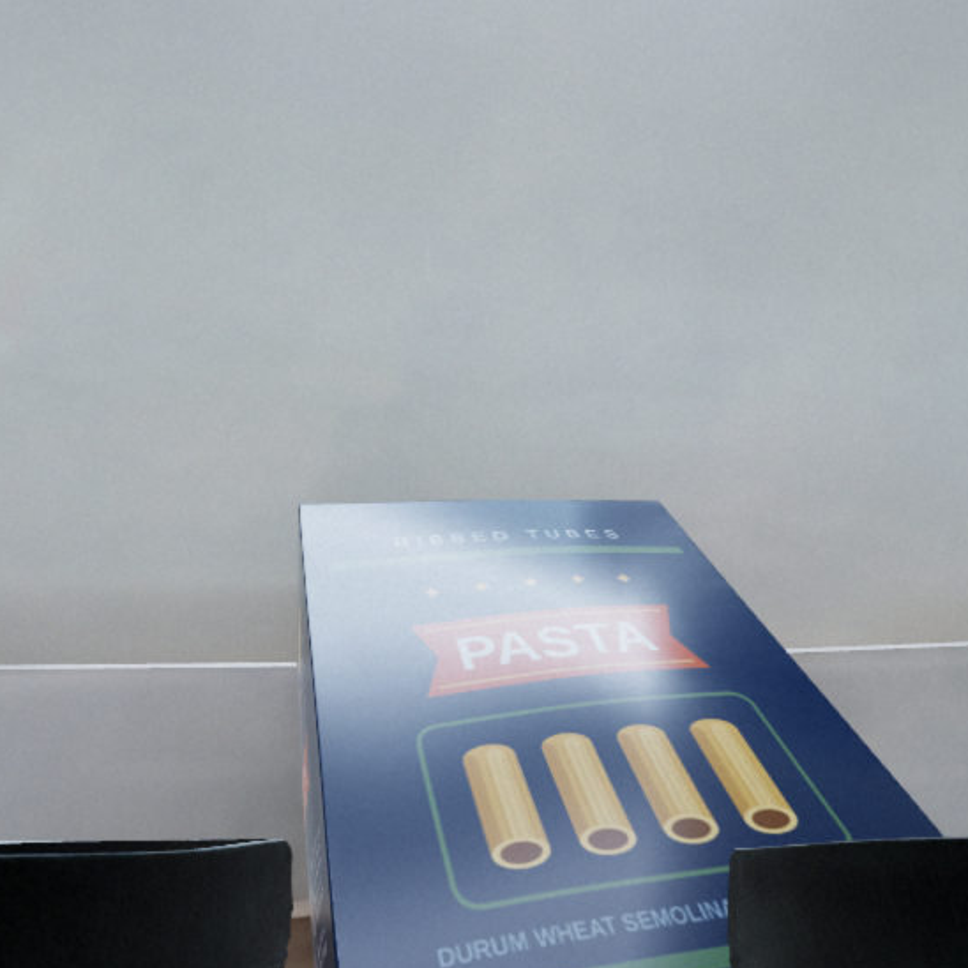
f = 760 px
Tell me the along-axis distance from the gripper's tips to the spot at (721, 942). [centimeters] Answer in a sentence. -> The spot at (721, 942) lies ahead of the gripper tips, along the gripper axis, by 5.5 cm.
Robot, is the spot at (453, 933) under 4 cm from your finger tips? Reply YES or NO. -> NO
How far ahead along the tool axis is the spot at (804, 737) from the TCP (centimeters)? Answer in a sentence. -> The forward offset of the spot at (804, 737) from the gripper's fingertips along the gripper's pointing direction is 11.0 cm.
Is the spot at (721, 942) right of the gripper or left of it? Answer in a sentence. -> Measured against the claw, the spot at (721, 942) lies right.
What's the image-vertical offset of the spot at (721, 942) from the gripper's line in the wrist camera (centimeters)? Answer in a sentence. -> To bring the jaws onto the spot at (721, 942) vertically in the wrist view, the gripper should travel 7.6 cm down.
Is the spot at (804, 737) left or right of the gripper, and by how much (centimeters)? Answer in a sentence. -> The side-to-side move that centers the gripper on the spot at (804, 737) is 8.4 cm right.
